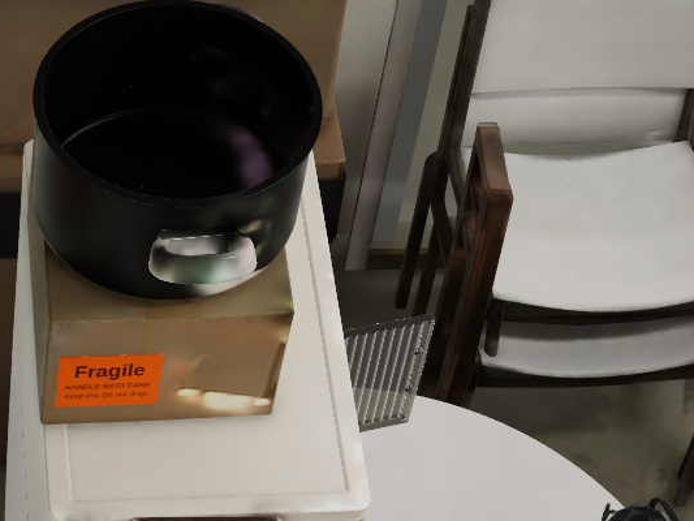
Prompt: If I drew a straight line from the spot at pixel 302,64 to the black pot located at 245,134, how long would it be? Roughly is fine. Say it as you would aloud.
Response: Fourteen centimetres.

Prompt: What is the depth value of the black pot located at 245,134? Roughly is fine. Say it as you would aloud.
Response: Two hundred thirty-four centimetres.

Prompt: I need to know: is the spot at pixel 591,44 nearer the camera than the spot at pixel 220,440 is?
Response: No.

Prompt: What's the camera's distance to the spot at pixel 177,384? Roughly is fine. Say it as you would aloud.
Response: Two hundred twenty-seven centimetres.

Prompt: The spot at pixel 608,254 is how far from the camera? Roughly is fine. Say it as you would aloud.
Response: Three hundred eighty-six centimetres.

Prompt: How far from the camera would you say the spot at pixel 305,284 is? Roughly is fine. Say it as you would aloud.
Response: Two hundred forty-four centimetres.

